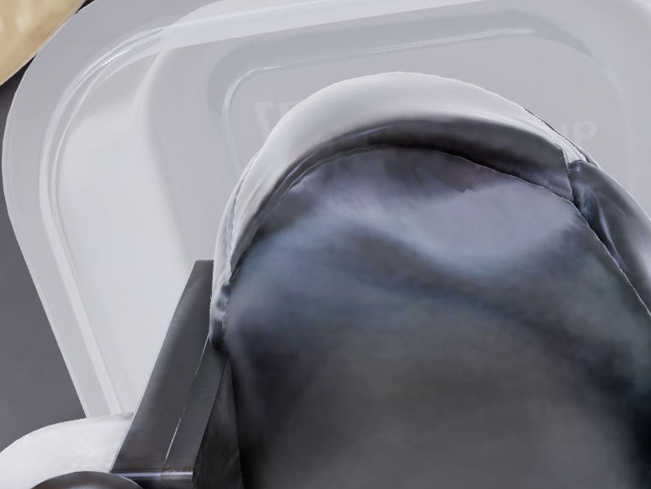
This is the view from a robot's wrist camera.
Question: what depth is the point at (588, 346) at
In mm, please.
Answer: 88 mm

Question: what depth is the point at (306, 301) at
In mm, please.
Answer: 93 mm

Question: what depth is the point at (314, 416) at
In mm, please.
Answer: 99 mm

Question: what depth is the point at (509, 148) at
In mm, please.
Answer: 95 mm

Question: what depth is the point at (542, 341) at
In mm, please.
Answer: 88 mm

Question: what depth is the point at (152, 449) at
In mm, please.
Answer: 86 mm

